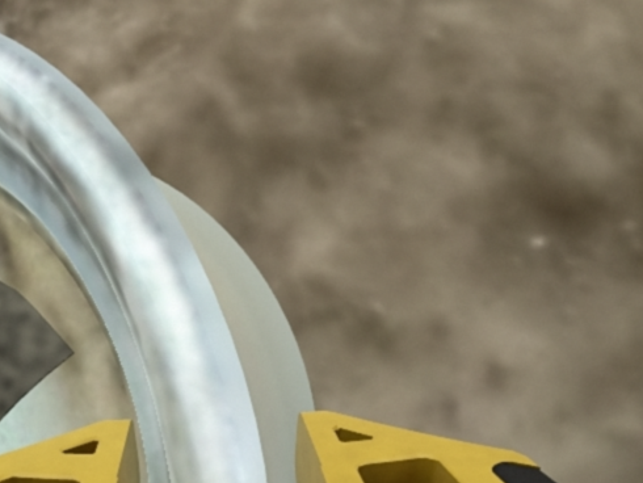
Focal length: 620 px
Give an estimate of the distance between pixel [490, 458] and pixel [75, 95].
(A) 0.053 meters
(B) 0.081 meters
(B)
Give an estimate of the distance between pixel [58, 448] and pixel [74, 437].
0.004 meters
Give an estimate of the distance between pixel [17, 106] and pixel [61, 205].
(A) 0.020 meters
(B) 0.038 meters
(A)
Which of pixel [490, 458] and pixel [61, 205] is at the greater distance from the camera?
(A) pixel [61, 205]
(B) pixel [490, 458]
(A)
